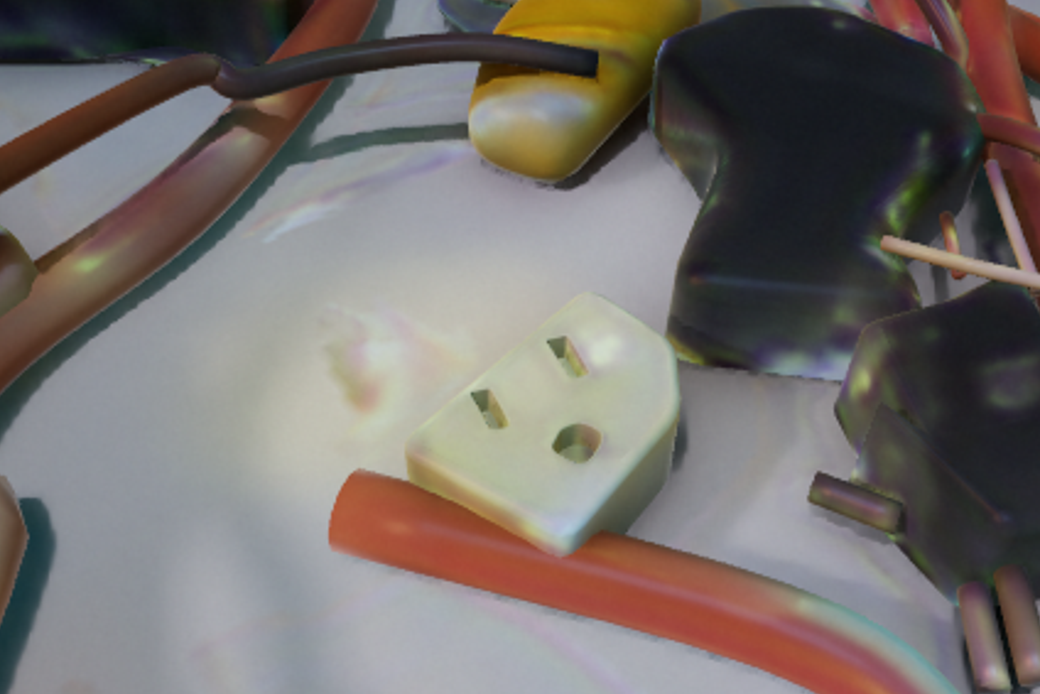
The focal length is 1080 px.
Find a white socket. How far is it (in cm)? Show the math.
Location: (550, 440)
Opposite edges: (498, 362), (632, 523)
Span in the image = √((632 − 498)² + (523 − 362)²) = 209 px
Actual span ≈ 2.5 cm
Depth = focal length × actual span / span in the image = 1080 × 2.5 / 209 = 12.9 cm
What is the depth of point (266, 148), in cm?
16.8
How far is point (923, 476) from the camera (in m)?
0.126
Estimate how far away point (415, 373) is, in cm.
14.7
